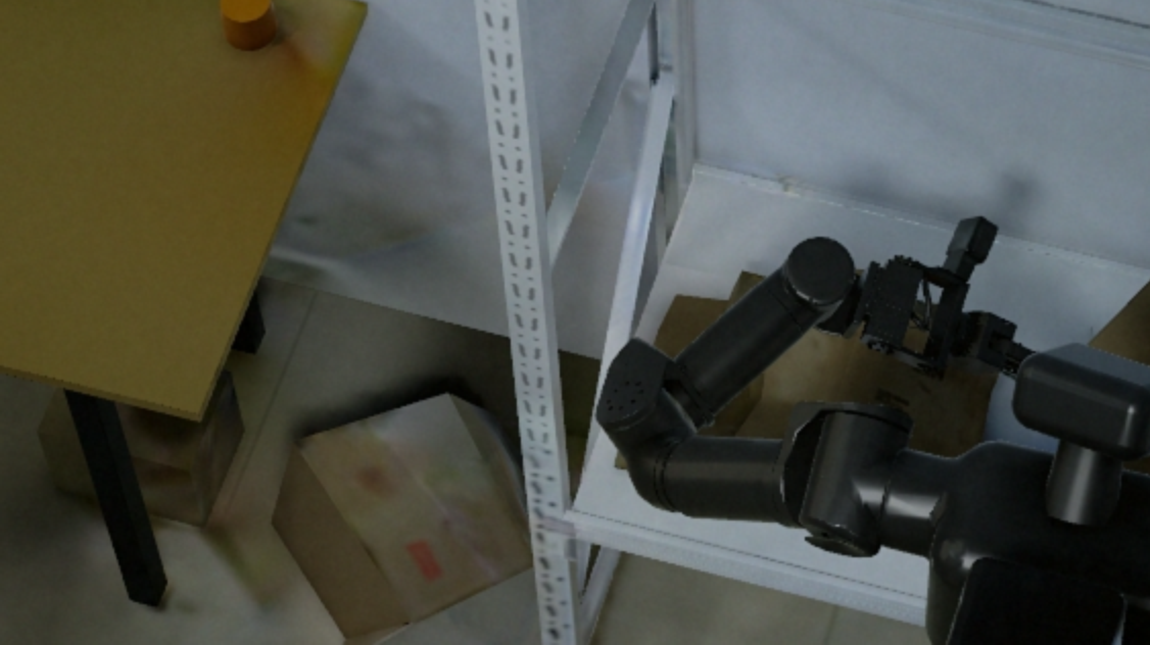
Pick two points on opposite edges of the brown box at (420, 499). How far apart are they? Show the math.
Real span ≈ 31.6 cm
Endpoints: (296, 562), (518, 451)
Apparent span = √((518 − 296)² + (562 − 451)²) = 248 px
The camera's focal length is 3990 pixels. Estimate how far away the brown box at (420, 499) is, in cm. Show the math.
Distance = focal length × real span / apparent span = 3990 × 31.6 / 248 = 508.4 cm
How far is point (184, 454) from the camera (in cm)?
503.5
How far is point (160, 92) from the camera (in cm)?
465.8
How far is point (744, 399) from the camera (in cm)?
450.2
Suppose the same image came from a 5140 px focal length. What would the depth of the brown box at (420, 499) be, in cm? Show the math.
Distance = focal length × real span / apparent span = 5140 × 31.6 / 248 = 654.9 cm
